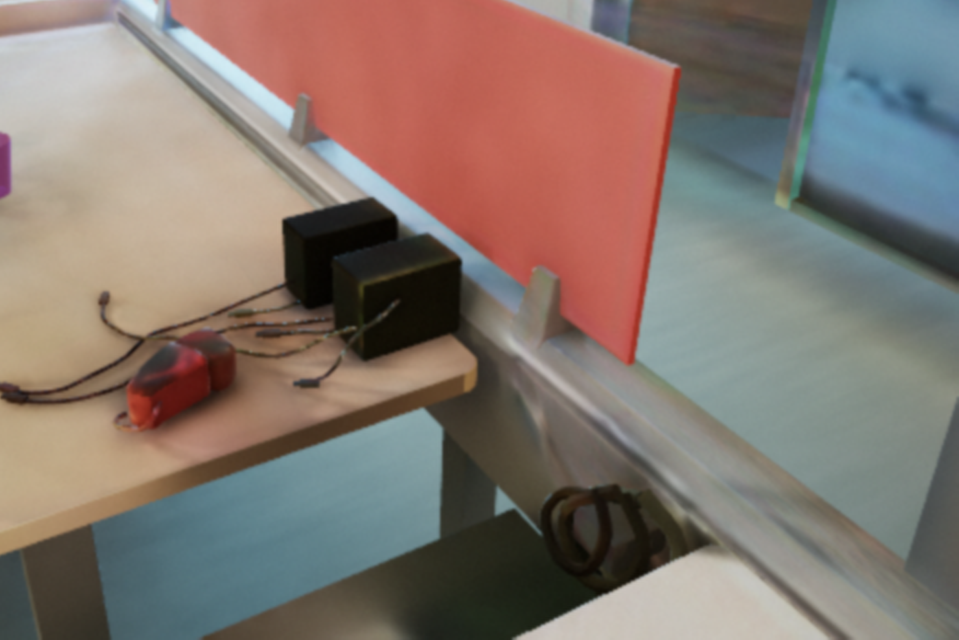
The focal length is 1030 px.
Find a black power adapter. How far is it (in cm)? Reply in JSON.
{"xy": [423, 275], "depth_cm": 112.2}
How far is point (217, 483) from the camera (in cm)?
204.0
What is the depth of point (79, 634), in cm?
126.1
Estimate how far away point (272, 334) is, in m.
1.170
